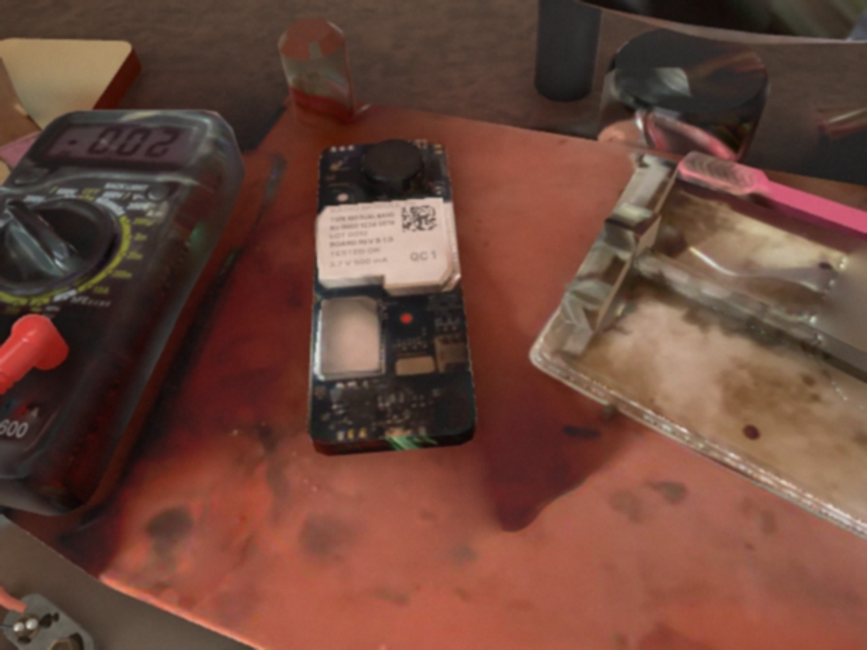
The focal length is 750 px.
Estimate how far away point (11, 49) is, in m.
0.347
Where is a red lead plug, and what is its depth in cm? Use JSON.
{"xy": [16, 354], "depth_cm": 17.8}
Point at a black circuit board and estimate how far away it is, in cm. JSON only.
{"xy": [365, 341], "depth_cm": 21.1}
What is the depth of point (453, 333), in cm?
21.3
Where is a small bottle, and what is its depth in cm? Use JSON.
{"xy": [306, 54], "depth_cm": 25.8}
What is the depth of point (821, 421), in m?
0.190
